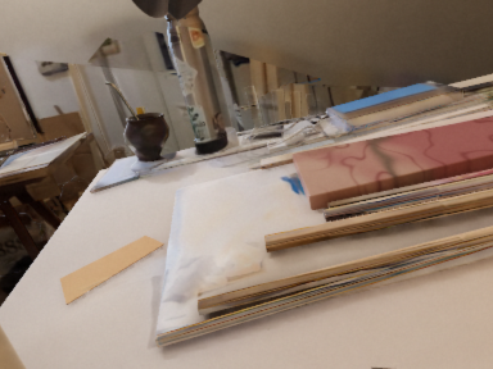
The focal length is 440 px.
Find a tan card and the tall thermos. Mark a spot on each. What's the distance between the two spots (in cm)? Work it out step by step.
Tan card: at (98, 274), depth ~ 54.9 cm
Tall thermos: at (197, 58), depth ~ 85.1 cm
Offset across the image ~ 36.2 cm
Depth offset = 85.1 - 54.9 = 30.2 cm
Straight-line distance = sqrt(offset across the image**2 + depth offset**2) = sqrt(36.2**2 + 30.2**2) = 47.1 cm
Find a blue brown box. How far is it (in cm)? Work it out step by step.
Position in the image: (424, 96)
Edges: (343, 120), (461, 88)
Span in pixels = sqrt((461 - 343)**2 + (120 - 88)**2) = 122 px
True span ~ 25.5 cm
Distance from the camera = focal length * true span / span in pixels = 440 * 25.5 / 122 = 92.0 cm
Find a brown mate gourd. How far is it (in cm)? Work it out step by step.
Position in the image: (150, 126)
Edges: (126, 127), (164, 116)
Span in pixels = sqrt((164 - 126)**2 + (127 - 116)**2) = 40 px
True span ~ 7.8 cm
Distance from the camera = focal length * true span / span in pixels = 440 * 7.8 / 40 = 85.8 cm
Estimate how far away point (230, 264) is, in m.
0.47
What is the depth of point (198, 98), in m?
0.88
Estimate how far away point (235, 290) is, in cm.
43.7
